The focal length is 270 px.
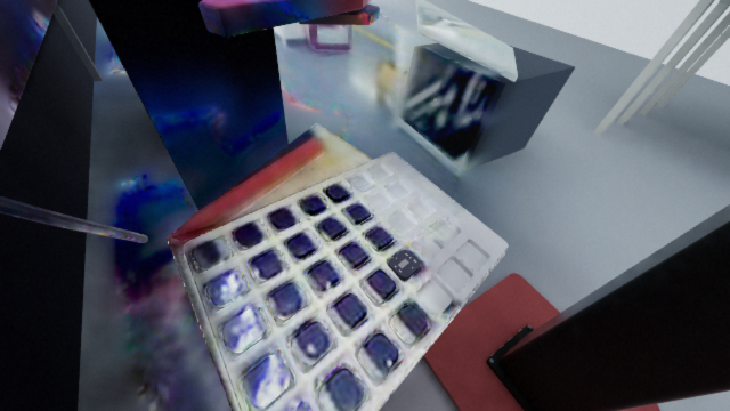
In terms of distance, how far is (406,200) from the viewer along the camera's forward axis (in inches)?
21.50

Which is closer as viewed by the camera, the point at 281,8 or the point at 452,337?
the point at 281,8

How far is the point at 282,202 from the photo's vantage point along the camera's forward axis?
19.24 inches

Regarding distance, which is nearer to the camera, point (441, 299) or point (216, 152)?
point (441, 299)

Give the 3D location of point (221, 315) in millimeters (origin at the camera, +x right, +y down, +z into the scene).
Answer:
(-178, 137, 335)

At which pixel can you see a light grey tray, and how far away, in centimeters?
(469, 254), 48.4 centimeters

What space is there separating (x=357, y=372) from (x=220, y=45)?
0.581 m

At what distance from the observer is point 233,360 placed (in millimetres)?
304

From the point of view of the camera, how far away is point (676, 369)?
39.3 centimetres

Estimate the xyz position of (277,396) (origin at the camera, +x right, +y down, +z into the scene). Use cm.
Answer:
(-9.5, 20.9, 29.5)

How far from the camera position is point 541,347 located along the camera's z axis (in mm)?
586

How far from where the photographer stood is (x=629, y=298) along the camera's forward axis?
0.415 m

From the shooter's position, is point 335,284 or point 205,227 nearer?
point 335,284

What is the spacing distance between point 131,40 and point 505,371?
3.460ft

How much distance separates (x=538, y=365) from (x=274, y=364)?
1.991ft

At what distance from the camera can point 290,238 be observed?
439 millimetres

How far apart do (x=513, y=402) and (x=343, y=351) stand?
623 mm

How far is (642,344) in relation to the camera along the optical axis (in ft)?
1.377
